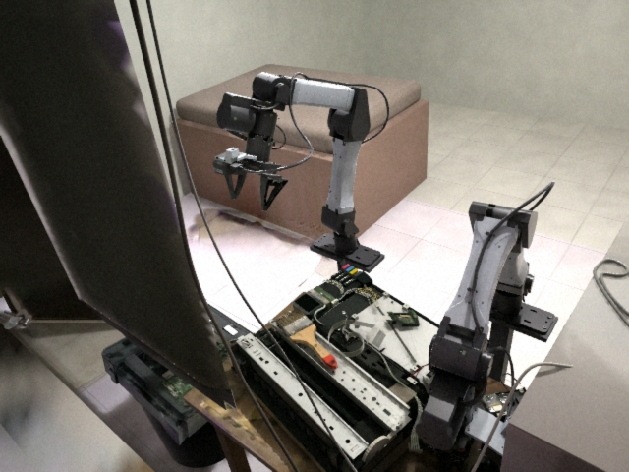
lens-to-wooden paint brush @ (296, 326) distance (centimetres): 103.4
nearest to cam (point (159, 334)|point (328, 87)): point (159, 334)
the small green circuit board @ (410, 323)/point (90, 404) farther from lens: point (90, 404)
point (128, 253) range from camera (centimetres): 81.7
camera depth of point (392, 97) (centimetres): 246.0
